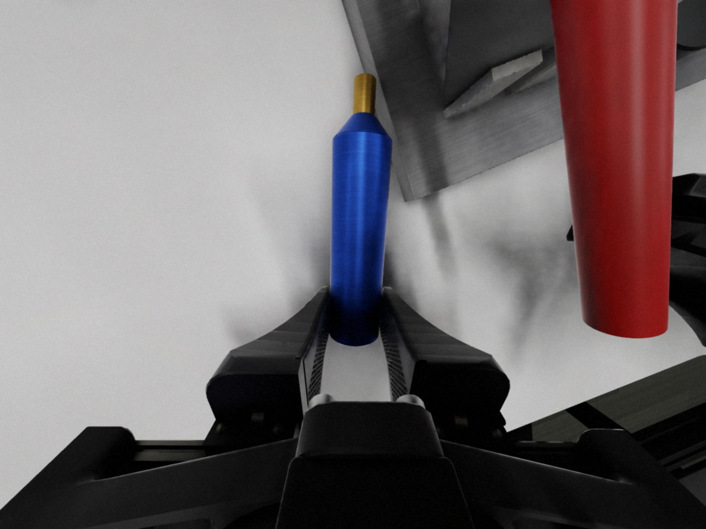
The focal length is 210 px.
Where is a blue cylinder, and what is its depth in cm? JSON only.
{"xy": [353, 328], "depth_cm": 10.2}
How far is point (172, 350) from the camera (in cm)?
12.0
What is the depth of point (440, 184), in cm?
10.8
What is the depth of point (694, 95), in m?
0.135
